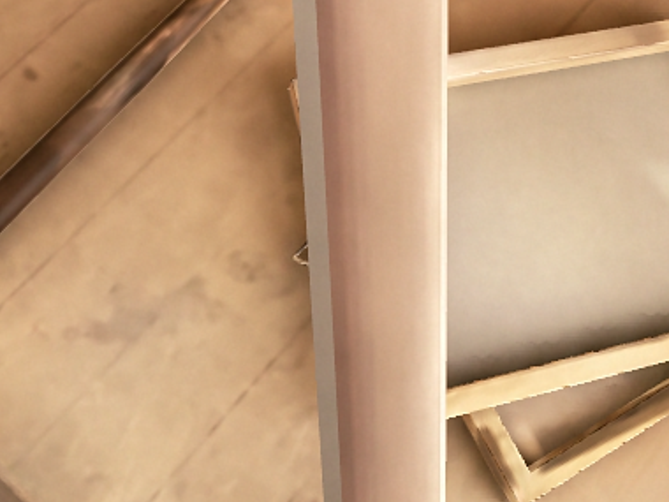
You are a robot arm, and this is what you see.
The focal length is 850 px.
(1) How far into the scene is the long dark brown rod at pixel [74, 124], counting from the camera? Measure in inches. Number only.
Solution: 14.7
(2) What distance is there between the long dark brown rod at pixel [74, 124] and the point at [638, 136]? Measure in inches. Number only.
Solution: 10.4
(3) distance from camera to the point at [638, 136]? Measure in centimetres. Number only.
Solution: 41.5
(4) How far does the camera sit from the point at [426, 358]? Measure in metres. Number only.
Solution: 0.087
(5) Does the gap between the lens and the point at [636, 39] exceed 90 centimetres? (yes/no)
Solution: no
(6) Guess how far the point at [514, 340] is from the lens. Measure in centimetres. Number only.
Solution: 38.3
